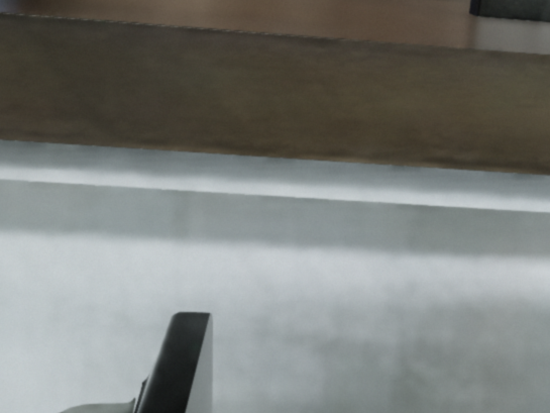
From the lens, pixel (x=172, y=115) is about 14.1 cm away.
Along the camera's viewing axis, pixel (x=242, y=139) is 14.2 cm out.
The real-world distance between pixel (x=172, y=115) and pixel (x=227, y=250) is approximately 12.4 cm.
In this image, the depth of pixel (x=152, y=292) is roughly 26.6 cm.
